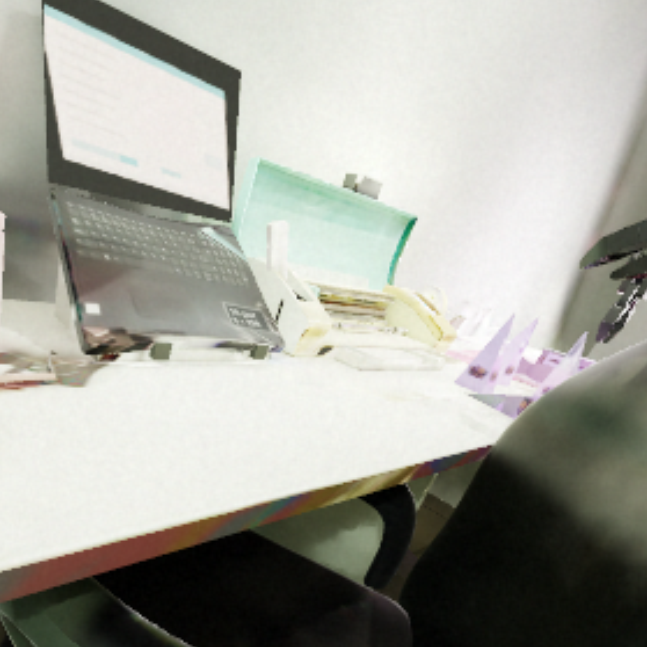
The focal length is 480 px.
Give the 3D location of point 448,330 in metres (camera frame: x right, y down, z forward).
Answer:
(0.254, 0.039, 1.293)

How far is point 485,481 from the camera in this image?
70.5 centimetres

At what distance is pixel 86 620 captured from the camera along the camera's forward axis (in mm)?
265

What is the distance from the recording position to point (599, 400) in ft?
1.986

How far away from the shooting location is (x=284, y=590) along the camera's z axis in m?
0.653

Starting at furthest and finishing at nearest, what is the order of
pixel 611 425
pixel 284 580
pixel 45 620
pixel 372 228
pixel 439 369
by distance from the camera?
1. pixel 372 228
2. pixel 439 369
3. pixel 284 580
4. pixel 611 425
5. pixel 45 620

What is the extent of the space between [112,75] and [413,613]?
88.7 centimetres

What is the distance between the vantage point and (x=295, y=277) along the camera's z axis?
37.54 inches

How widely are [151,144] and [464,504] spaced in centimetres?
70.6

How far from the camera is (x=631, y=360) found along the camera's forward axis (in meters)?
0.646

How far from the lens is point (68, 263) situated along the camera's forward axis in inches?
22.65

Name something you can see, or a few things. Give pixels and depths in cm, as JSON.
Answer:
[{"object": "laptop", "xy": [149, 93], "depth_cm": 78.2}]

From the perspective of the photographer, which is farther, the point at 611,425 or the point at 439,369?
the point at 439,369

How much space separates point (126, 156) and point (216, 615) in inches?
26.57

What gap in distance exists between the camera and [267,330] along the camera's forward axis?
808 mm

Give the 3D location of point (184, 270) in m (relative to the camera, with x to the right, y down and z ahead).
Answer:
(-0.219, -0.081, 0.746)

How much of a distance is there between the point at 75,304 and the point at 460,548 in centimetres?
60.0

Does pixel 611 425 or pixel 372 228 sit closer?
pixel 611 425
